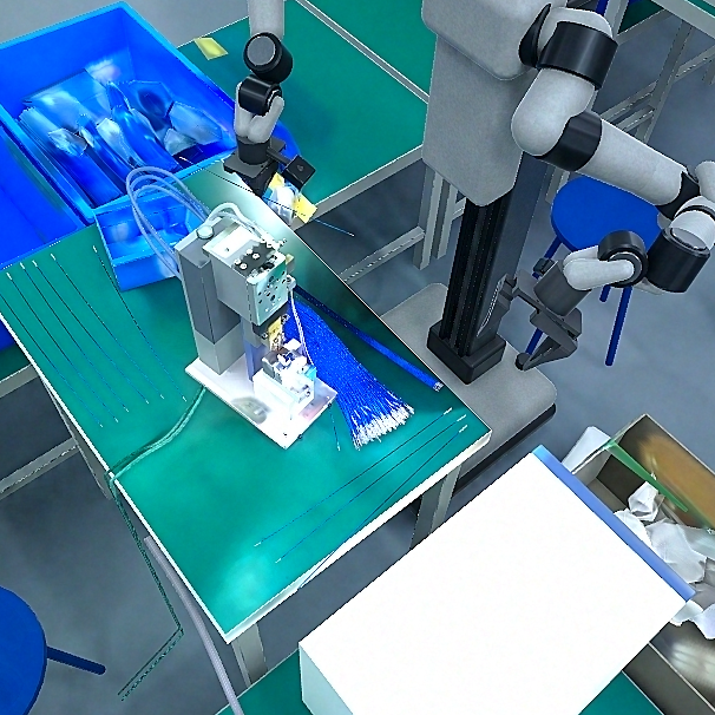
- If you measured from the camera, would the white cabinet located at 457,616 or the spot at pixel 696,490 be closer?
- The white cabinet located at 457,616.
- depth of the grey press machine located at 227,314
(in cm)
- 115.4 cm.
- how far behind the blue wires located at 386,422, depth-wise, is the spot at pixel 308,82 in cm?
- 89.5 cm.
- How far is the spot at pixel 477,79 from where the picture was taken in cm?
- 124.7 cm.
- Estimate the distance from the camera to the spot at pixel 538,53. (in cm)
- 113.1 cm.
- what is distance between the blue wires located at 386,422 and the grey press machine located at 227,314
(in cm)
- 29.4 cm.
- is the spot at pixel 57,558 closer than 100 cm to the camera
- No.
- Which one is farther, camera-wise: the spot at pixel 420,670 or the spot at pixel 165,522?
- The spot at pixel 165,522.
